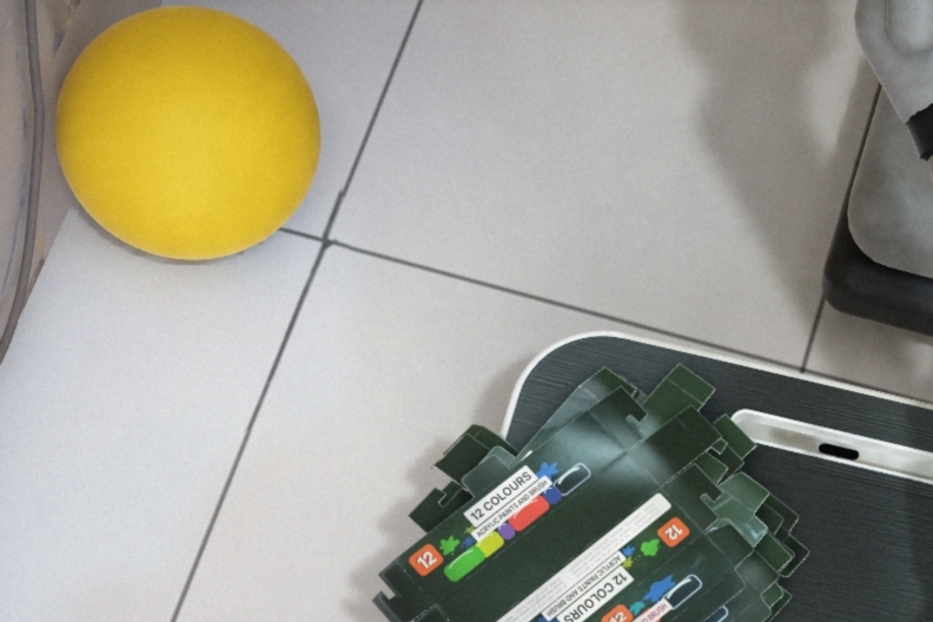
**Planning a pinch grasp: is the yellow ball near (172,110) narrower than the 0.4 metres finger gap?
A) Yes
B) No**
A

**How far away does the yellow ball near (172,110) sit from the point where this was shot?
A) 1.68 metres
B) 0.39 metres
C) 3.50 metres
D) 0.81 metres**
A

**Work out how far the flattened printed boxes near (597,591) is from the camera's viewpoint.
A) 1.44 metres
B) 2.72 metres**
A

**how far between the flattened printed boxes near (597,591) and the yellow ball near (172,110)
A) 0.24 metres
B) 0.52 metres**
B

